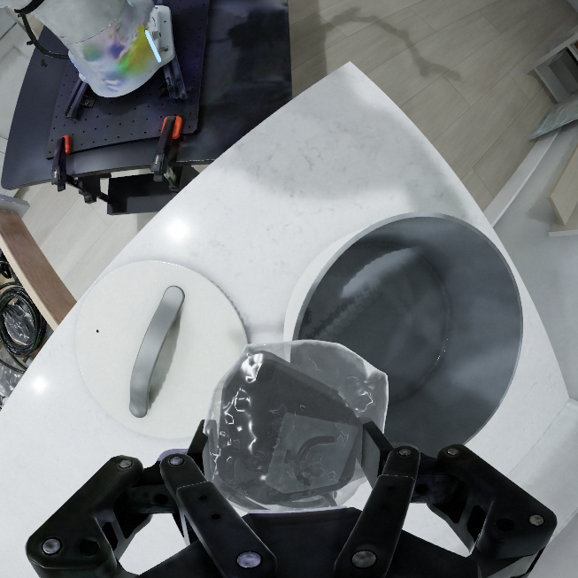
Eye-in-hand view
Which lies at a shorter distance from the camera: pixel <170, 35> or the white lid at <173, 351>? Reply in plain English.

The white lid at <173, 351>, by the look of it.

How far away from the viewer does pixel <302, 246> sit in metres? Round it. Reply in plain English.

It's 0.31 m away.

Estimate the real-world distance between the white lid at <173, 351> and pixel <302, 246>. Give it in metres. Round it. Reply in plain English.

Just about 0.17 m.

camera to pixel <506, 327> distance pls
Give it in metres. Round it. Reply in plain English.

Close to 0.23 m.

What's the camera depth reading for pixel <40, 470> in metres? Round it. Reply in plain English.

0.30 m.

